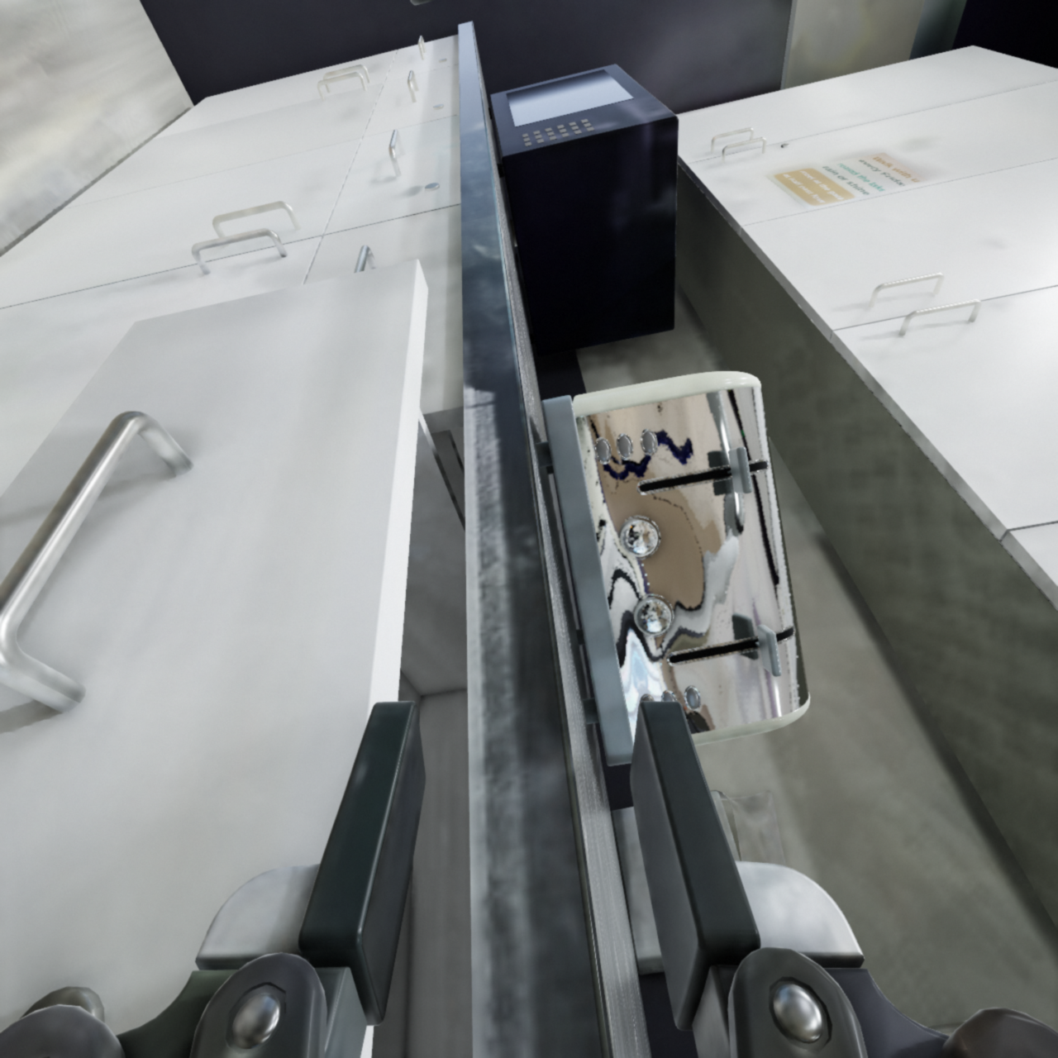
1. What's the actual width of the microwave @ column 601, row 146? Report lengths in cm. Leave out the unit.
33.2
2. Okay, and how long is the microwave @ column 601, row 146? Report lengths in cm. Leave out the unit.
64.6
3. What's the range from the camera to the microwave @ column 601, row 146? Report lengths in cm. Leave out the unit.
102.8
